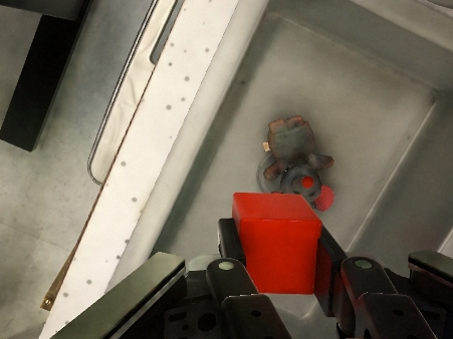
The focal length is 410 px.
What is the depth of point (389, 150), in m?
0.307
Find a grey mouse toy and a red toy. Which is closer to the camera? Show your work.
Grey mouse toy: at (304, 165), depth ≈ 29.5 cm
Red toy: at (271, 239), depth ≈ 14.6 cm
Depths: 14.6 < 29.5
Answer: red toy
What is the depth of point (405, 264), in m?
0.267
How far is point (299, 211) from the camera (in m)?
0.153
